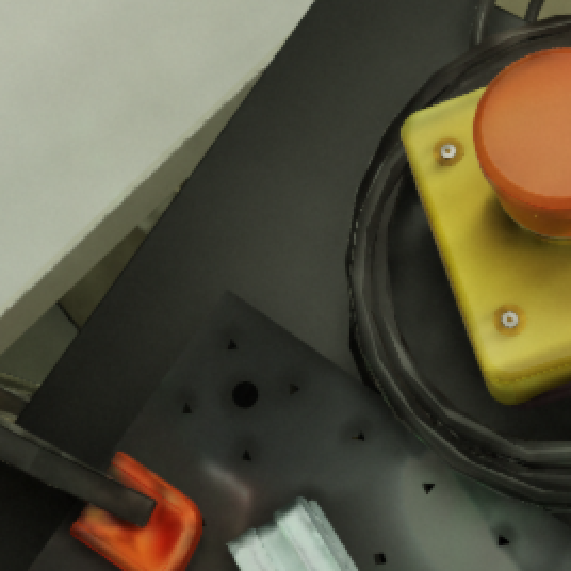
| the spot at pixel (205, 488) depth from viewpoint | 35 centimetres |
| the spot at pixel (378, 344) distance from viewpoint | 33 centimetres |
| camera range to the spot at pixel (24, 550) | 37 centimetres |
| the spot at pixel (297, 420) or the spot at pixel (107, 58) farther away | the spot at pixel (107, 58) |
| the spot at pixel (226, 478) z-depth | 35 centimetres |
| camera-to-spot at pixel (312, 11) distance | 40 centimetres |
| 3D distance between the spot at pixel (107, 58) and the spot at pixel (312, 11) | 17 centimetres |
